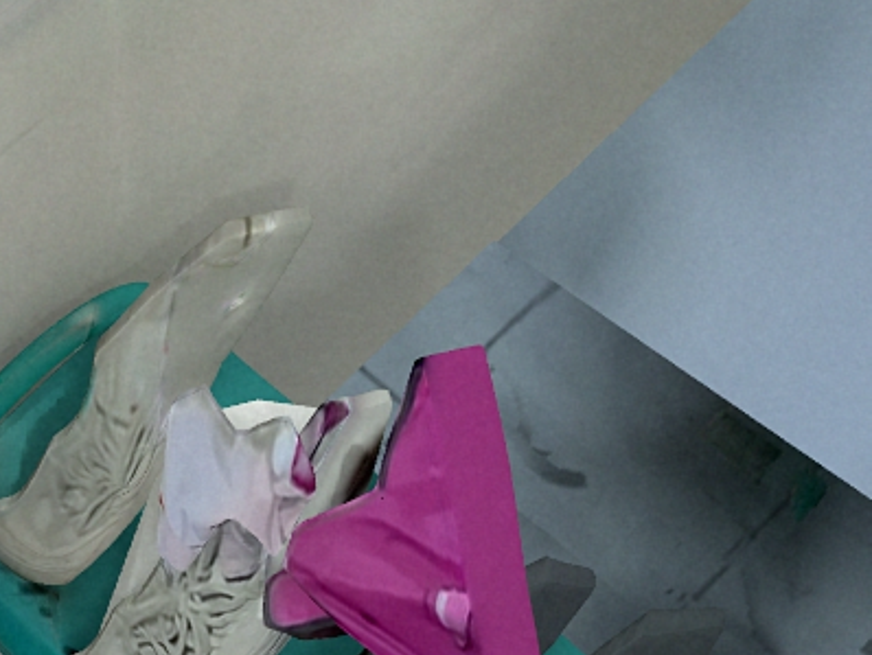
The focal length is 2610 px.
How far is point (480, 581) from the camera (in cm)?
163.4
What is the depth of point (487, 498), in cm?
166.4
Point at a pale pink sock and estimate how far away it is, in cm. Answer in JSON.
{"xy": [272, 452], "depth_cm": 167.8}
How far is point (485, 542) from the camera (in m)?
1.647
